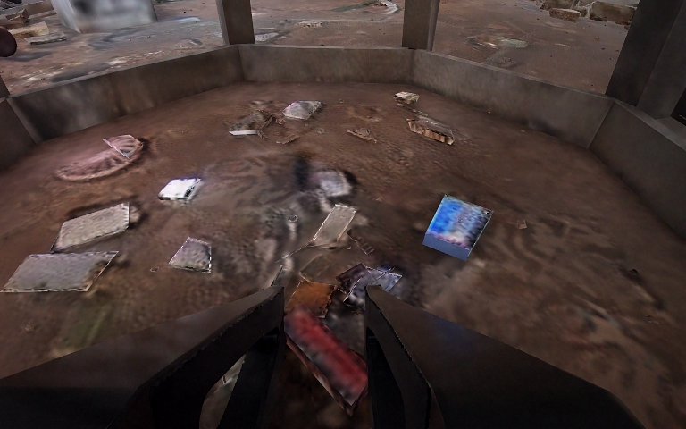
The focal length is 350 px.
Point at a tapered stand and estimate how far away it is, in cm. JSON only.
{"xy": [607, 126], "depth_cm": 24.2}
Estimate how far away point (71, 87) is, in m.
0.250
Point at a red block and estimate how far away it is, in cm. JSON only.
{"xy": [340, 369], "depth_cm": 9.4}
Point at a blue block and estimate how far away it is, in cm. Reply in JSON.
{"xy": [463, 227], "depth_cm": 17.2}
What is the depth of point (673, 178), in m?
0.192
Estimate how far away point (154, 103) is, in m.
0.294
